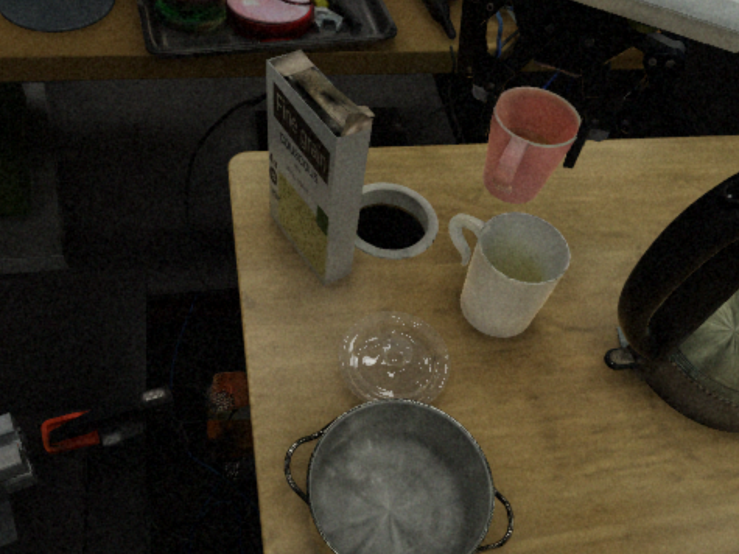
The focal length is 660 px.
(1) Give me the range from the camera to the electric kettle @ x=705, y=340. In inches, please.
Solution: 19.0
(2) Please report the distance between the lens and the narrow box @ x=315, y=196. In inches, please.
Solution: 20.1
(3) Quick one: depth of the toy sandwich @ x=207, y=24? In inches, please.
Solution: 35.2
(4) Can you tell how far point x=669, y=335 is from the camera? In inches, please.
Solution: 19.9
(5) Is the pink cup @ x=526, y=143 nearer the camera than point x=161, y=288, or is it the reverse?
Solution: pink cup @ x=526, y=143
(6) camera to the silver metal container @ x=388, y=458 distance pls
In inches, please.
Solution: 19.0
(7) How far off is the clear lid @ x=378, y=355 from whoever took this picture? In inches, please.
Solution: 20.7
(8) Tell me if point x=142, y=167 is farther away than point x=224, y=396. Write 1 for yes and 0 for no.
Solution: 1
